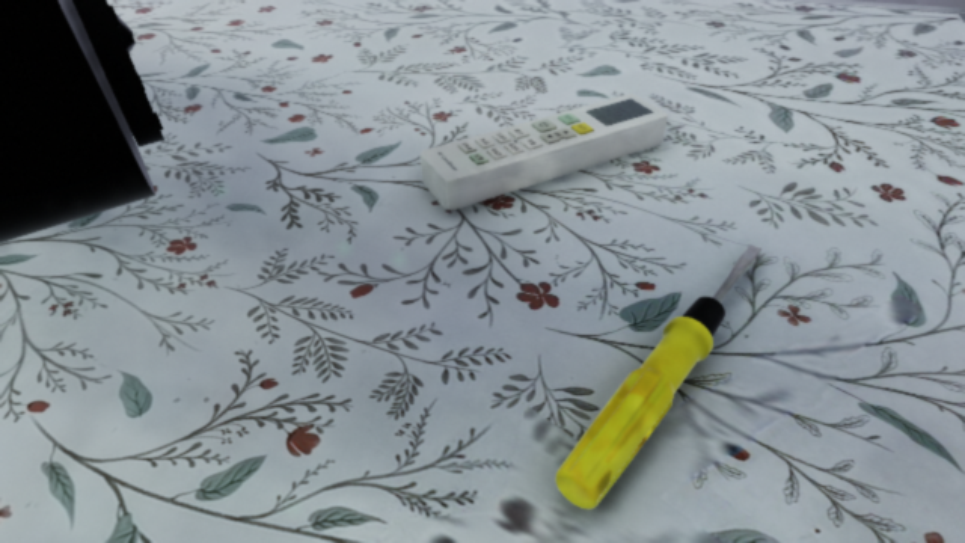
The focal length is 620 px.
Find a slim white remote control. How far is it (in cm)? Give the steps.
Pixel: (602, 141)
Opposite edges: (424, 183), (667, 116)
Apparent span = √((667 − 424)² + (183 − 116)²) = 252 px
Physical span ≈ 14.9 cm
Distance from the camera = focal length × physical span ÷ apparent span = 620 × 14.9 ÷ 252 = 36.7 cm
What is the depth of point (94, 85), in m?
0.10
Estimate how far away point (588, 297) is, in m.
0.28
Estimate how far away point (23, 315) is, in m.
0.28
